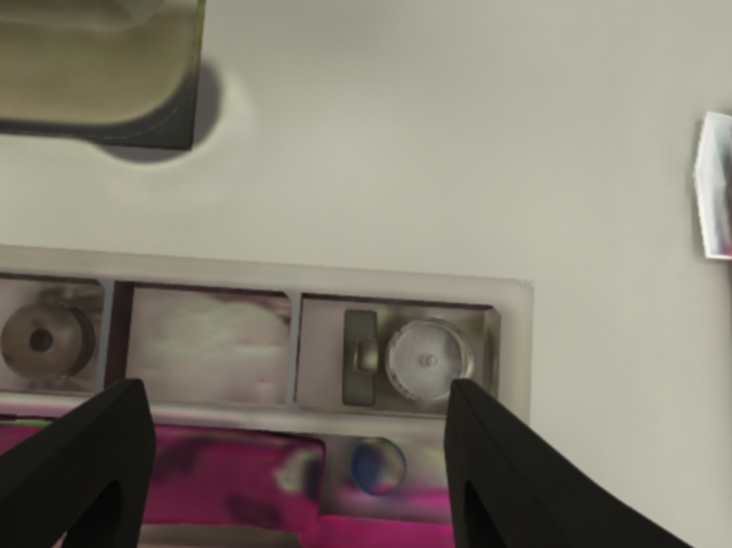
depth from camera for point <487, 542>
Report lengths in cm. Number only.
7.5
For the log: distance between the bobbin located at <28, 342> and the small round disc located at <389, 465>, in cm? Number only.
9.6
What's the z-distance of the small round disc located at <389, 465> from the camera, in cm? Number only.
14.3
